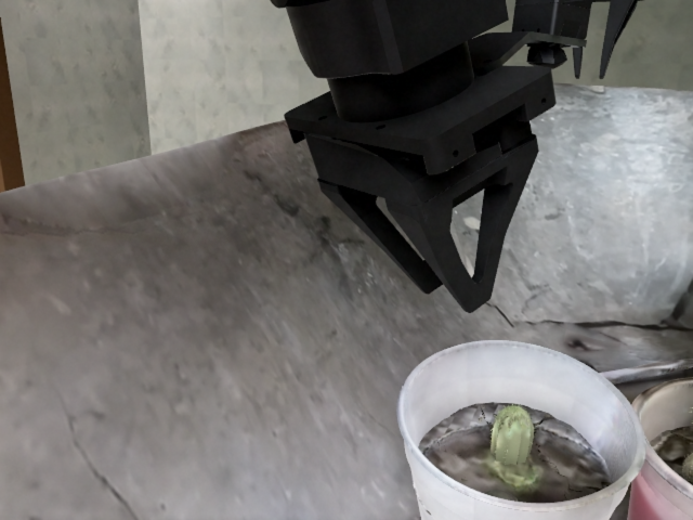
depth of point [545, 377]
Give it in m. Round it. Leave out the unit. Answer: 0.35
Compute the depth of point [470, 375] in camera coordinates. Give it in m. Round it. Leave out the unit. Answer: 0.35
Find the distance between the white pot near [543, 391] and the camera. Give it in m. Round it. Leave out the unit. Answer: 0.35
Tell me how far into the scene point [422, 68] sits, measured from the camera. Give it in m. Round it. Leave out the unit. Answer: 0.24
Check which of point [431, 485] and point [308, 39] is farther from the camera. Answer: point [431, 485]
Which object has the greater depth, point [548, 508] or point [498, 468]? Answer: point [498, 468]
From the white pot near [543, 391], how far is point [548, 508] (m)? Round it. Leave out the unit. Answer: 0.10
